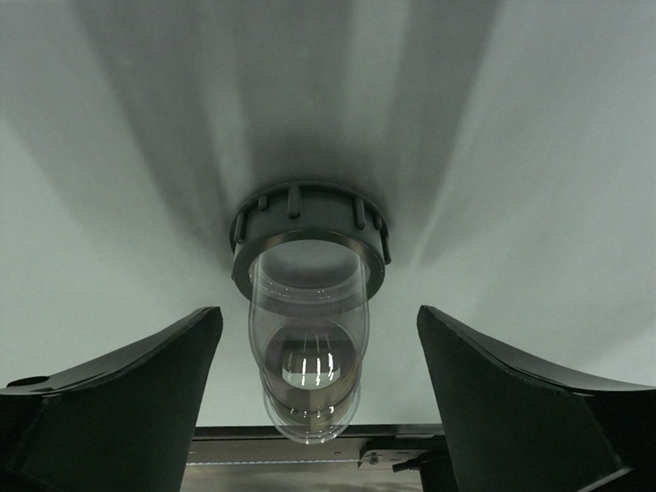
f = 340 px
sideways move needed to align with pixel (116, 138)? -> 6.6 cm to the left or so.
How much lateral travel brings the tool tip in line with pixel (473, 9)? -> 4.1 cm to the right to line up with pixel (473, 9).
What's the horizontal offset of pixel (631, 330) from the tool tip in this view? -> About 20.2 cm to the right, I think.
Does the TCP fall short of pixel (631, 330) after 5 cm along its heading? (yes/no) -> no
